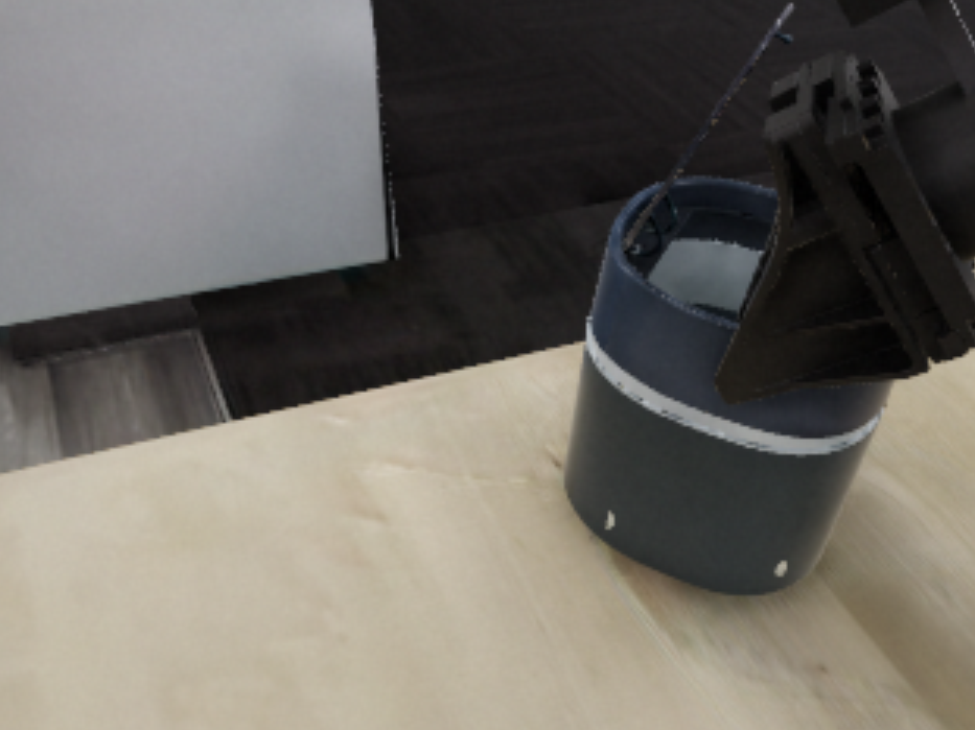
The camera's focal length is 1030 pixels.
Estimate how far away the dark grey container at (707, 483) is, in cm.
45.4
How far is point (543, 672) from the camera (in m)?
0.434
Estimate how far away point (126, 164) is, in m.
1.730
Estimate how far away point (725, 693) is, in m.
0.431
